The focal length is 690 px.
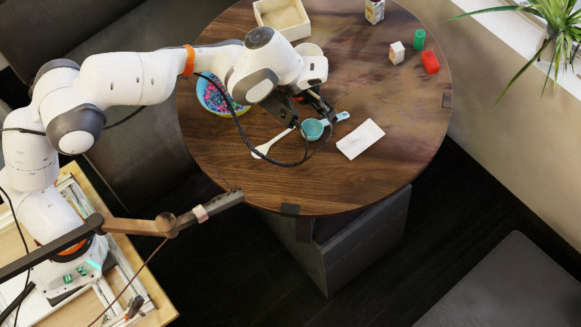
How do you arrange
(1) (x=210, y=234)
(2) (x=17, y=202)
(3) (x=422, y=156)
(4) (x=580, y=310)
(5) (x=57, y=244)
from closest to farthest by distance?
(5) (x=57, y=244) → (2) (x=17, y=202) → (3) (x=422, y=156) → (4) (x=580, y=310) → (1) (x=210, y=234)

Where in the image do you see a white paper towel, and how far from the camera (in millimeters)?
(373, 131), 1839 millimeters

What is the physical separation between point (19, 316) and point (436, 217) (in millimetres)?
1655

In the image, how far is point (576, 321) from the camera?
2225mm

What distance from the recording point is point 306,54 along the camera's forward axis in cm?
188.3

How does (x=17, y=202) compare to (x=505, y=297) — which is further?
(x=505, y=297)

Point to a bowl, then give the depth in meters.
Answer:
[199, 87], 1.871 meters

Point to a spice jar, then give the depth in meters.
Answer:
(371,12), 1.961 meters

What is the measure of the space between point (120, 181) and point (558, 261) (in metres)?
1.729

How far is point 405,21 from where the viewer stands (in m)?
2.001

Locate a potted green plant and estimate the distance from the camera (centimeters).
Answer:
(559, 41), 195.9 centimeters

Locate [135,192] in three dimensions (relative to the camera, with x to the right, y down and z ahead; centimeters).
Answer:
(-61.6, 11.6, 274.2)

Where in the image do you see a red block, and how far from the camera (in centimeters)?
(430, 62), 189.6 centimeters

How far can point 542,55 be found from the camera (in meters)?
2.091

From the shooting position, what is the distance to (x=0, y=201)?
3.019 m

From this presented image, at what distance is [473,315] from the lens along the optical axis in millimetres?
2263

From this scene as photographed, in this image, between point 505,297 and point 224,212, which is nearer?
point 505,297

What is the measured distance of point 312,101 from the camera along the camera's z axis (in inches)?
64.62

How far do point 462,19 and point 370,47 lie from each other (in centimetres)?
50.3

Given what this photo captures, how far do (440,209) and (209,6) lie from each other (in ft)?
4.184

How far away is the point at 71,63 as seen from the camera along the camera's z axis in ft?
4.729

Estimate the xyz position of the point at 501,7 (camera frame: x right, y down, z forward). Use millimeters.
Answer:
(617, -455, 2010)
